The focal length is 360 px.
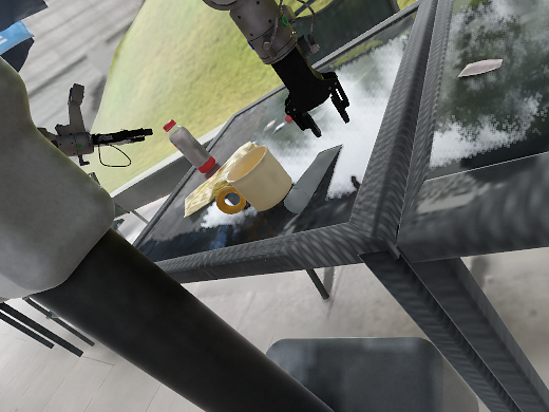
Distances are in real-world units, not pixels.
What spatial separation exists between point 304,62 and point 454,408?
2.205 ft

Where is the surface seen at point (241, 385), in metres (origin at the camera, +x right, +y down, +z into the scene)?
(-0.053, 0.279, 0.570)

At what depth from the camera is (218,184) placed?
34.11 inches

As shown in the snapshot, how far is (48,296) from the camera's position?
0.437m

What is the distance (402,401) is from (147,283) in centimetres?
52.4

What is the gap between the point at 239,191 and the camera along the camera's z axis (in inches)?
24.95

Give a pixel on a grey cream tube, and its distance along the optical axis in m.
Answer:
(310, 185), 0.566 m

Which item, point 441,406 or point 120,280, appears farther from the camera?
point 441,406

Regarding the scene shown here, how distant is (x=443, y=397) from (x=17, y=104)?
79.5 cm

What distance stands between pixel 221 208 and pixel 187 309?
19.5 cm

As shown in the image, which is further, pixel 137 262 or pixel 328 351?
pixel 328 351

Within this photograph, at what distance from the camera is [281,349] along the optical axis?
3.202 ft

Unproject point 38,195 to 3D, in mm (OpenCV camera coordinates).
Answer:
(-264, -11, 398)

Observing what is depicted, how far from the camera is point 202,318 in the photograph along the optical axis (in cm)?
54.9

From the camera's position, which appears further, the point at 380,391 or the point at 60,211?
the point at 380,391

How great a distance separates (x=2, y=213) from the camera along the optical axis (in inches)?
14.52

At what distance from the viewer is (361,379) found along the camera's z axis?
771mm

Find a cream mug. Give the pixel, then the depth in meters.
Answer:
[267, 189], 0.613 meters

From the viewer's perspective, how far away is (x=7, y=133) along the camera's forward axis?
1.256 ft
